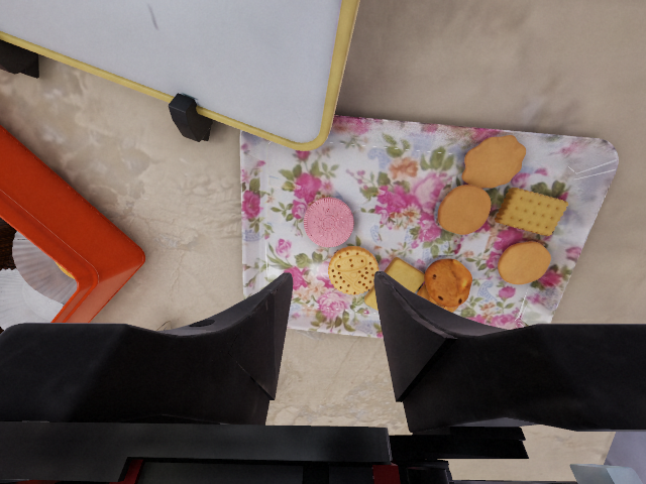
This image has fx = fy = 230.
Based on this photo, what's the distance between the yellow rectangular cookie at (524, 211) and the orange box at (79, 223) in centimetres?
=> 38.9
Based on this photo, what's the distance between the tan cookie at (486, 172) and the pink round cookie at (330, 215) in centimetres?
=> 13.2
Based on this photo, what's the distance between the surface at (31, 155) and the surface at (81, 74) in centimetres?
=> 9.1
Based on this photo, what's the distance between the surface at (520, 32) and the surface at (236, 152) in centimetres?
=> 24.0
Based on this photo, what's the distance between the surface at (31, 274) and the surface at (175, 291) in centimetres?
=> 12.2
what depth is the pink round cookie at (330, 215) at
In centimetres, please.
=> 20.4
